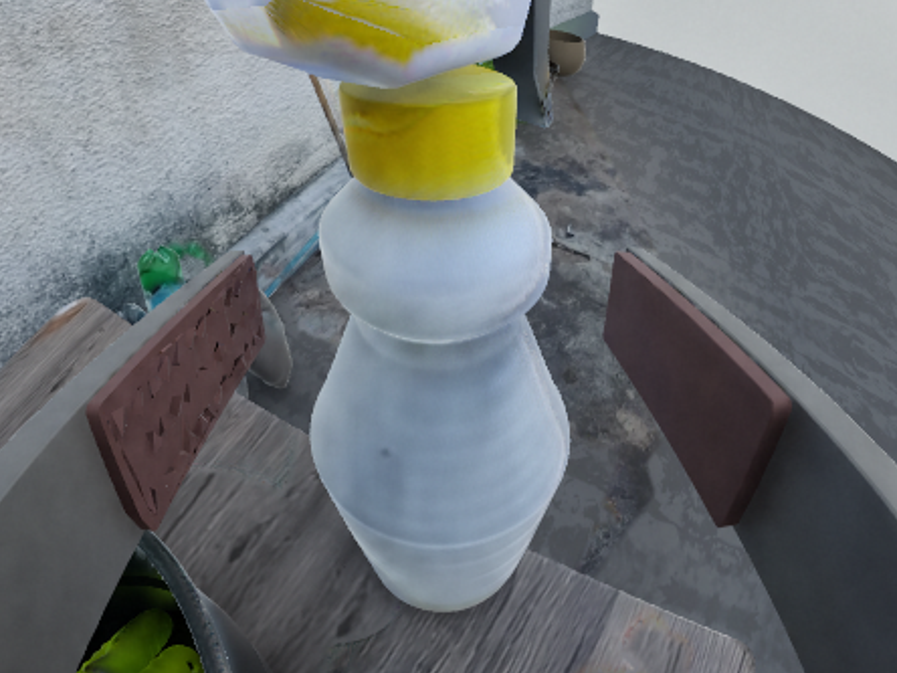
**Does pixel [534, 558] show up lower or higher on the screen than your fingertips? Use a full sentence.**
Pixel [534, 558] is lower in the camera image.

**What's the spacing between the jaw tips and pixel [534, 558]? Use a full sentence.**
The separation between the fingertips and pixel [534, 558] measures 206 mm.

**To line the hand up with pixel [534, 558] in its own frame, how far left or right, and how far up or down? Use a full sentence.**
To line the gripper up with pixel [534, 558] in its own frame, it should move 60 mm to the right and 182 mm down.

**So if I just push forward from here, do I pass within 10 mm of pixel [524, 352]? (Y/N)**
N.

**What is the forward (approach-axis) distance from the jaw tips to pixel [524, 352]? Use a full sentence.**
Along the tool axis, pixel [524, 352] sits beyond the tool tip by 6 mm.

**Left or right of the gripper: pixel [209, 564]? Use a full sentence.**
To grasp pixel [209, 564], the jaws have to slide left.

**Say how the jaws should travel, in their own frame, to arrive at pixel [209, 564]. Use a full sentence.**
In the end effector's own frame, reaching pixel [209, 564] takes a move of 126 mm to the left, 190 mm down and 68 mm forward.

